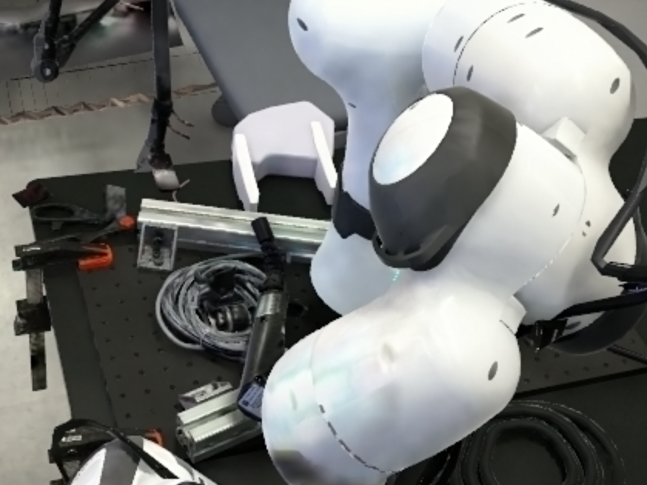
Query: I need to know which of the spot at pixel [553, 240] and the black cylinder at [262, 336] is farther from the camera.
Options: the spot at pixel [553, 240] | the black cylinder at [262, 336]
Result: the black cylinder at [262, 336]
Query: Report the depth value at the white u-shaped bracket at [281, 151].
Options: 1999 mm | 996 mm | 1411 mm | 2833 mm
Result: 1411 mm
Query: Is it the case that the spot at pixel [231, 119] is closer to the camera than the scissors at [116, 225]?
Options: No | Yes
Result: No
Query: How far back from the lens is the coiled grey cable at [221, 341]?
Options: 1184 mm | 547 mm
Result: 1184 mm
